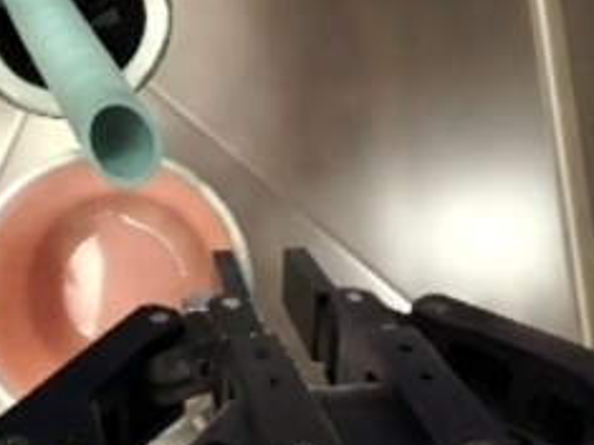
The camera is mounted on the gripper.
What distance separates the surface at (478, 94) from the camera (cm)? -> 31.2 cm
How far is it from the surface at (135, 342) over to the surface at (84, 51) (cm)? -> 6.2 cm
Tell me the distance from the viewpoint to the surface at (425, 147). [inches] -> 11.9 in
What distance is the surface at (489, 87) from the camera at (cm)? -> 31.4 cm
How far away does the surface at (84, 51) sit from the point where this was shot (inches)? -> 3.6 in
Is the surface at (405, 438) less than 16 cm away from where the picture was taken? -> yep
